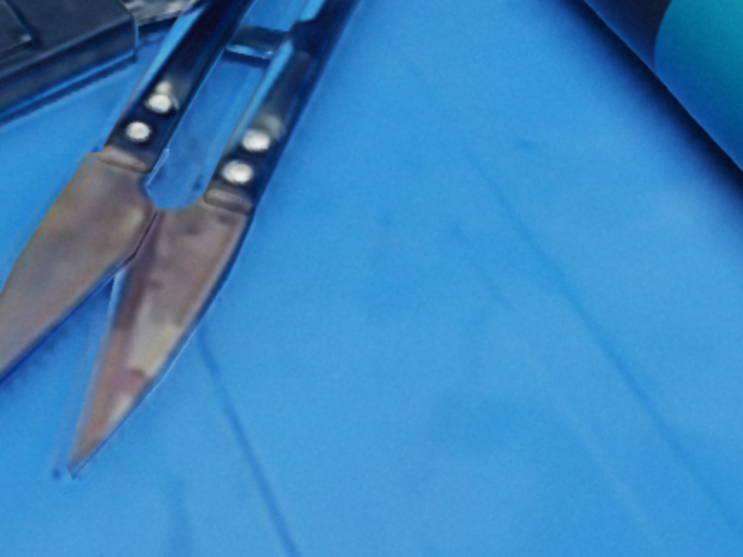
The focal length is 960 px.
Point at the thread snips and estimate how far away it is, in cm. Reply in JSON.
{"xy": [147, 317], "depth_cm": 12.3}
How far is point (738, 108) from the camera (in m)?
0.14
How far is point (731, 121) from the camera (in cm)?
14.3
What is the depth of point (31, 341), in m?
0.12
